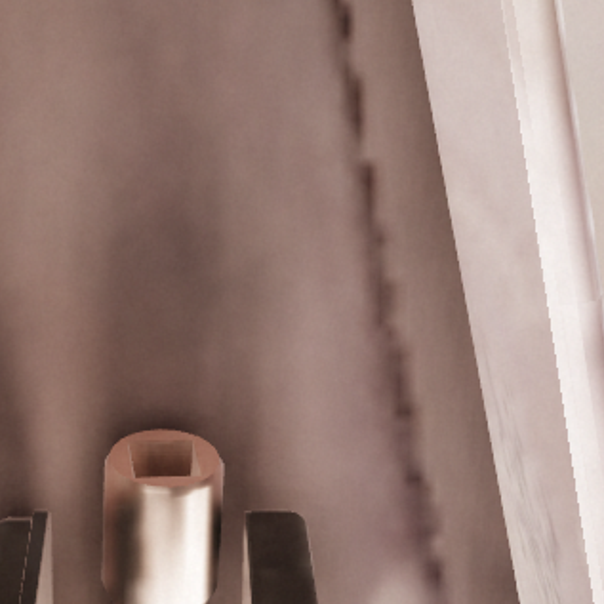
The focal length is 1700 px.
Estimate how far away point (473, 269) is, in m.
0.17
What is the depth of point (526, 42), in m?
0.12
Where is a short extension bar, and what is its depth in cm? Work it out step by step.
Pixel: (170, 576)
Endpoints: (102, 548), (218, 551)
Span in the image = sqrt((218 - 102)^2 + (551 - 548)^2) = 116 px
Real span: about 1.2 cm
Depth = focal length * real span / span in the image = 1700 * 1.2 / 116 = 17.6 cm
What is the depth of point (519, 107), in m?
0.12
